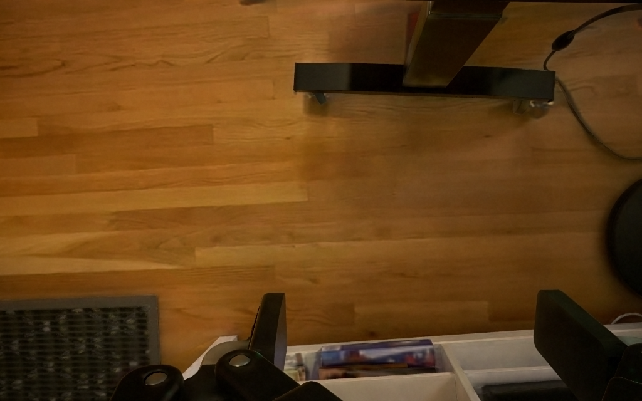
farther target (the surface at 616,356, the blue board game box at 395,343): the blue board game box at 395,343
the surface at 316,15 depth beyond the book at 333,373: 219 mm
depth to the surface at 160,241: 1294 mm
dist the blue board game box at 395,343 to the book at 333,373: 161 mm
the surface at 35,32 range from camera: 1323 mm
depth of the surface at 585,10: 1178 mm
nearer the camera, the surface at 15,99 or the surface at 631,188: the surface at 631,188
